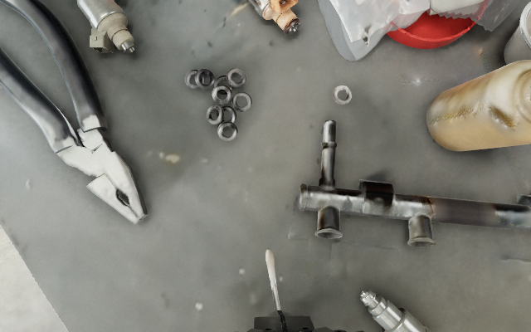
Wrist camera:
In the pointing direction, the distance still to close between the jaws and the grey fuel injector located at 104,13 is 38 millimetres.
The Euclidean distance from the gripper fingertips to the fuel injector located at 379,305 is 84 millimetres.
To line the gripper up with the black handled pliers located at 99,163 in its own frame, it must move 89 millimetres up.
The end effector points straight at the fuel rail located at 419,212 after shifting 99 millimetres to the right and 55 millimetres up.
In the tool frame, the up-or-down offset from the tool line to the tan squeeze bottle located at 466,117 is 114 millimetres up.
